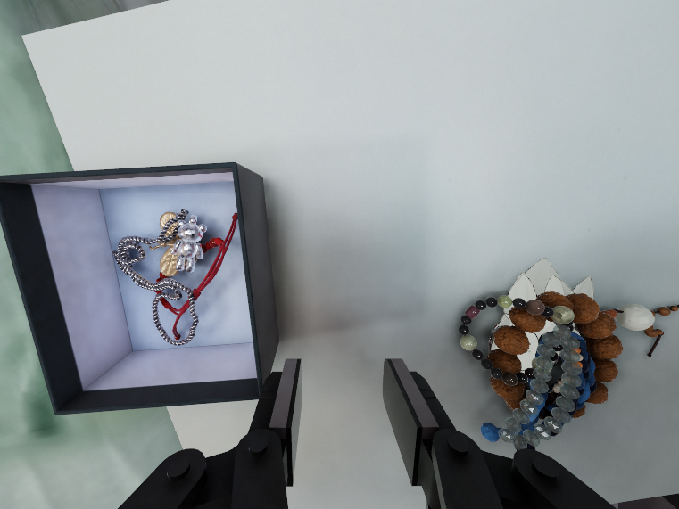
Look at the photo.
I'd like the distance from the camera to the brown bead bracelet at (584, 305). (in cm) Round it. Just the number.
18
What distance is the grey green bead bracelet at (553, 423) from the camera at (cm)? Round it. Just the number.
17
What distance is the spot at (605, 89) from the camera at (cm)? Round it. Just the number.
18
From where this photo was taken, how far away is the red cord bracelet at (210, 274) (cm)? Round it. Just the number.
15
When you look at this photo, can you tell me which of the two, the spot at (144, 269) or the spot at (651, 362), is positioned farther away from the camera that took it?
spot at (651, 362)
